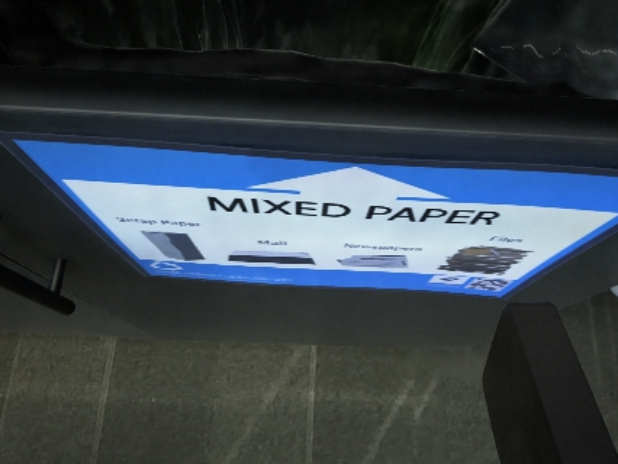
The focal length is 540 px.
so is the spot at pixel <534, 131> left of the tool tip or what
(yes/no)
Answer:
No.
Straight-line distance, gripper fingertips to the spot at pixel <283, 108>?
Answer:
4.8 in.
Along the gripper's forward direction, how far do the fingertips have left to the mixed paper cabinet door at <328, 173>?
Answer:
4.9 in.
